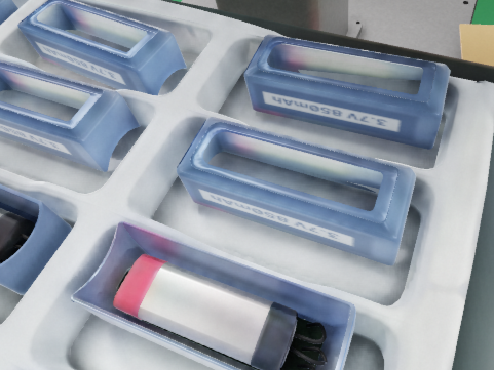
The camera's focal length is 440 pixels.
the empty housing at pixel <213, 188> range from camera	0.150 metres
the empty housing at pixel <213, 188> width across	0.033 metres
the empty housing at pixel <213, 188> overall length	0.078 metres
